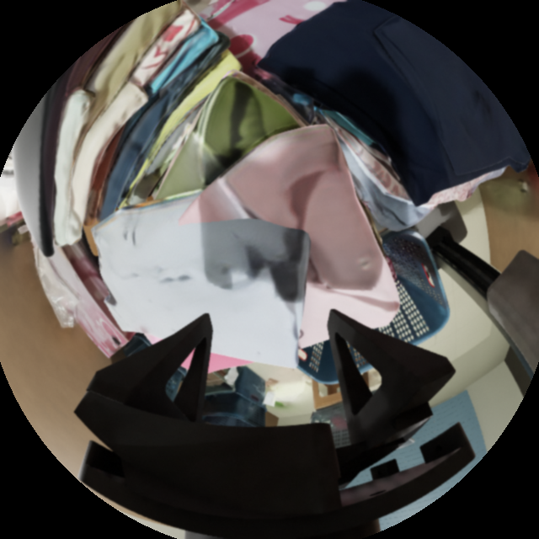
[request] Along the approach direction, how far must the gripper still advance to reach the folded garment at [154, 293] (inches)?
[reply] Looks like 1.9 inches.
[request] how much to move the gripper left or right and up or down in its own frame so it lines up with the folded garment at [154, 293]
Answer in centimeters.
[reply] Move the gripper 10.7 centimeters to the left and 1.4 centimeters down.
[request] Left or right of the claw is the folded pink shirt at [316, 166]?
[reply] Right for the folded pink shirt at [316, 166].
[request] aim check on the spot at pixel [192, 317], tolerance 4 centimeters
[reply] no
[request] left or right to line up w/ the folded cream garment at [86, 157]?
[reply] Left.
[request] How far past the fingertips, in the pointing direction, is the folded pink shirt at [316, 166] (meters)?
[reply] Around 0.016 meters forward.
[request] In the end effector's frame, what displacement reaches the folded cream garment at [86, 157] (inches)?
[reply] In the gripper's own frame, the offset from the fingertips to the folded cream garment at [86, 157] is 6.9 inches to the left, 5.0 inches up and 2.4 inches forward.
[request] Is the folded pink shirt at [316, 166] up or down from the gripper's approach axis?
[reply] In the end effector's frame, the vertical direction toward the folded pink shirt at [316, 166] is up.
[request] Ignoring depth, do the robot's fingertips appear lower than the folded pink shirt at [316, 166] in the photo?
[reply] Yes.
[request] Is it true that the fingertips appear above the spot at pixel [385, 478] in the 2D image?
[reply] Yes.
